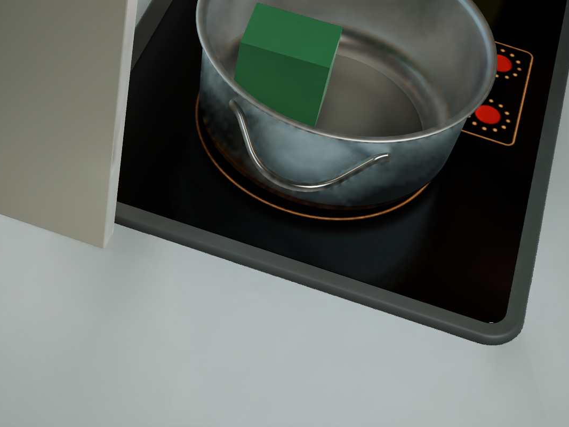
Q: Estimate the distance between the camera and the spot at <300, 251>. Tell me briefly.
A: The camera is 17.7 inches from the spot at <300, 251>.
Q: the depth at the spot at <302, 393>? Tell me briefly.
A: Roughly 16.2 inches.
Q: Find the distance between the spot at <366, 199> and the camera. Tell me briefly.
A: It's about 17.9 inches away.
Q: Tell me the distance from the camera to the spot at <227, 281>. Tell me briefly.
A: Estimated at 17.3 inches.
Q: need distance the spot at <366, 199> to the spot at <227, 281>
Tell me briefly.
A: It comes to 2.5 inches.
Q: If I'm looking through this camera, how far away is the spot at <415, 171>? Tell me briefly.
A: I'd estimate 17.8 inches.
